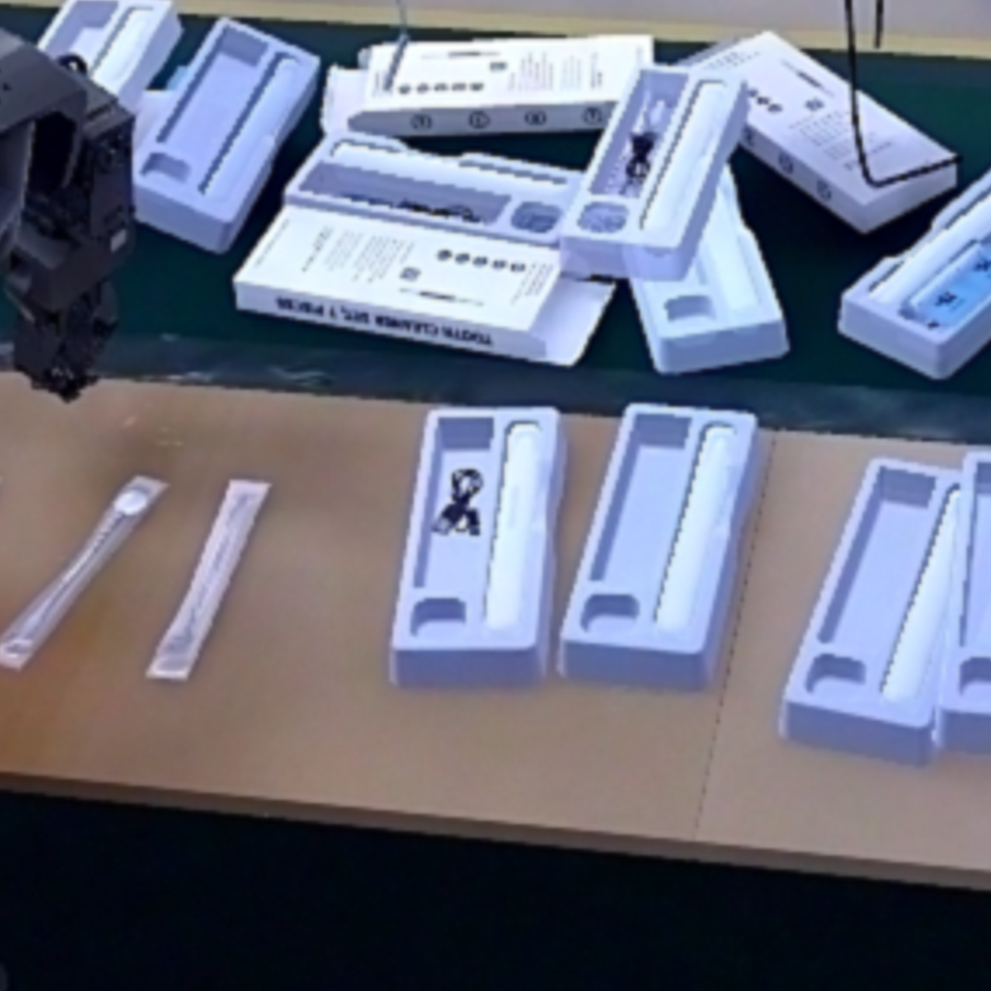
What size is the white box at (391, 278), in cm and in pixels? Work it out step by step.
Real span: about 27.5 cm
Opposite edges: (251, 255), (600, 314)
Span in pixels = sqrt((600 - 251)^2 + (314 - 255)^2) = 354 px
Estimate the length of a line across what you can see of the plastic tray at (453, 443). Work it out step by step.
Real span: about 9.9 cm
Opposite edges: (406, 541), (552, 554)
Span in pixels = sqrt((552 - 406)^2 + (554 - 541)^2) = 147 px
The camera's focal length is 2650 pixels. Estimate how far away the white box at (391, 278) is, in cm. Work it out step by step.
Distance from the camera = focal length * real span / span in pixels = 2650 * 27.5 / 354 = 205.9 cm
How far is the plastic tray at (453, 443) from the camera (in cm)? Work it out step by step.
Distance from the camera = focal length * real span / span in pixels = 2650 * 9.9 / 147 = 178.5 cm
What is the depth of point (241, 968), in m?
2.485
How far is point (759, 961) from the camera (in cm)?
247.0
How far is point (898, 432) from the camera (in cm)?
189.3
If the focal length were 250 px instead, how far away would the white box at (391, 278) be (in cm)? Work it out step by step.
Distance from the camera = focal length * real span / span in pixels = 250 * 27.5 / 354 = 19.4 cm
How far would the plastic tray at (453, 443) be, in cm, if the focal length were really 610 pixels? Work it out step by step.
Distance from the camera = focal length * real span / span in pixels = 610 * 9.9 / 147 = 41.1 cm
